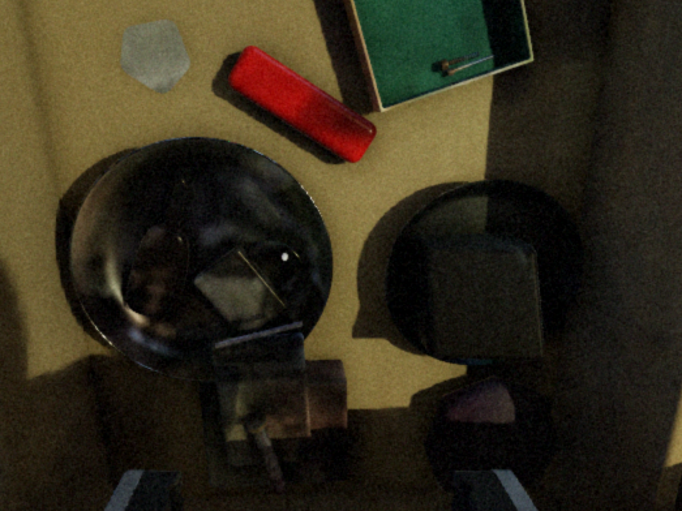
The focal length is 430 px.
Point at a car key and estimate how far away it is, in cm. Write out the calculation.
Pixel: (168, 253)
Endpoints: (148, 316), (182, 178)
Span in pixels = √((182 - 148)² + (316 - 178)²) = 142 px
Real span ≈ 7.6 cm
Depth = focal length × real span / span in pixels = 430 × 7.6 / 142 = 23.0 cm
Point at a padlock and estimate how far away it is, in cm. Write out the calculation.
Pixel: (231, 287)
Endpoints: (217, 310), (294, 249)
Span in pixels = √((294 - 217)² + (310 - 249)²) = 98 px
Real span ≈ 5.3 cm
Depth = focal length × real span / span in pixels = 430 × 5.3 / 98 = 23.3 cm
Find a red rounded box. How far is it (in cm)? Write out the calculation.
Pixel: (337, 129)
Endpoints: (236, 62), (367, 148)
Span in pixels = √((367 - 236)² + (148 - 62)²) = 157 px
Real span ≈ 7.2 cm
Depth = focal length × real span / span in pixels = 430 × 7.2 / 157 = 19.7 cm
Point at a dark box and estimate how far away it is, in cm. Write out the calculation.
Pixel: (493, 317)
Endpoints: (477, 233), (477, 358)
Span in pixels = 358 - 233 = 125 px
Real span ≈ 6.2 cm
Depth = focal length × real span / span in pixels = 430 × 6.2 / 125 = 21.3 cm
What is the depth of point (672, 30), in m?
0.173
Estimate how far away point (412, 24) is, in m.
0.202
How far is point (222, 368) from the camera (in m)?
0.214
